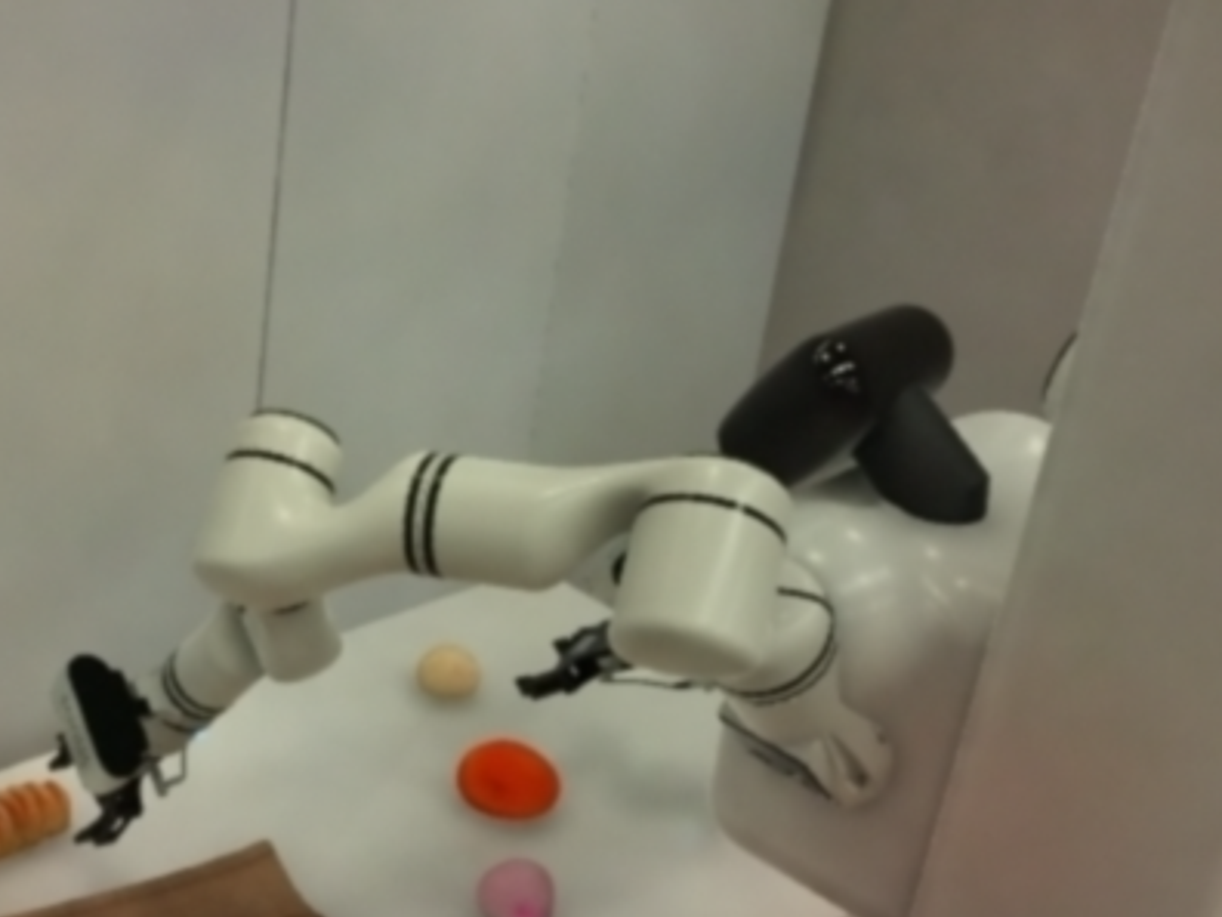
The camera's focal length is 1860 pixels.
Question: the red round fruit at (529, 788) how wide
Reply in plain English.
Answer: 9 cm or so.

